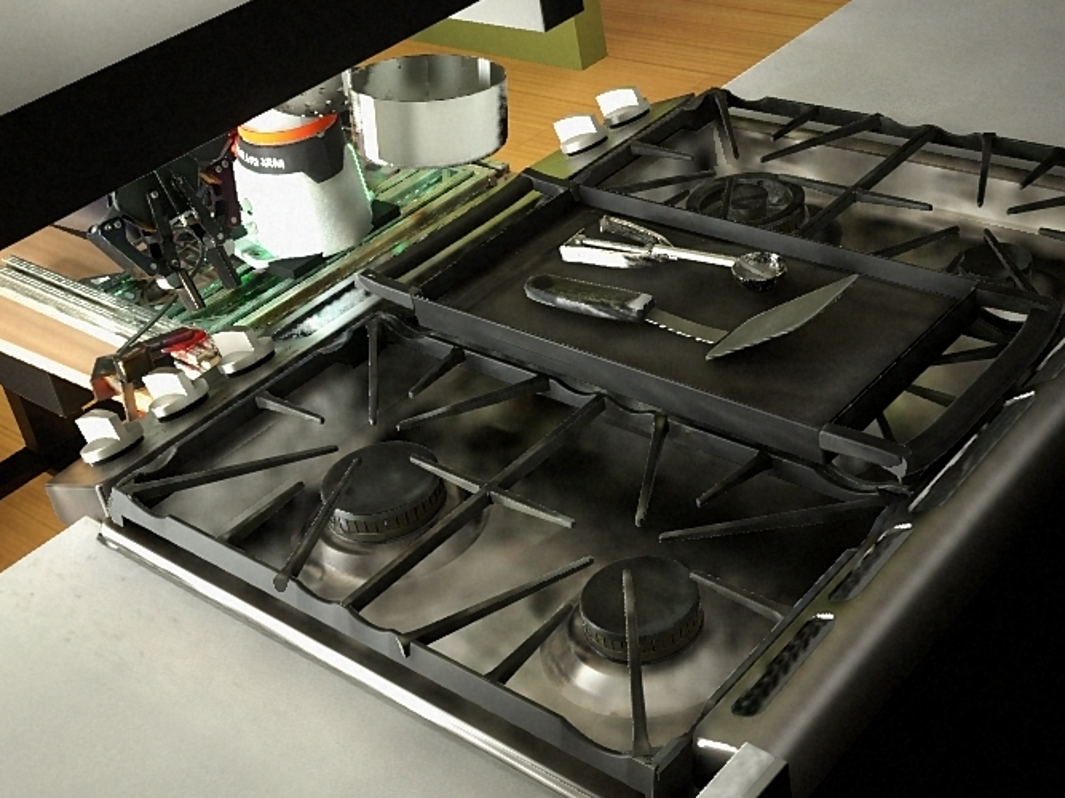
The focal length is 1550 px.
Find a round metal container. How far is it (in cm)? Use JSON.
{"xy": [438, 94], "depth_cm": 74.7}
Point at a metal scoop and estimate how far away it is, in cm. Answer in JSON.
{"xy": [749, 270], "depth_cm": 120.8}
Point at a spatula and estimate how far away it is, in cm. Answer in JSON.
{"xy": [583, 294], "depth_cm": 120.2}
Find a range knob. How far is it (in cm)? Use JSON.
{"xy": [237, 359], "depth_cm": 128.3}
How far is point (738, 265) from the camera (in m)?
1.204
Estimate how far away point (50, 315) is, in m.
1.845
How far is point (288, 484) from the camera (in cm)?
123.4
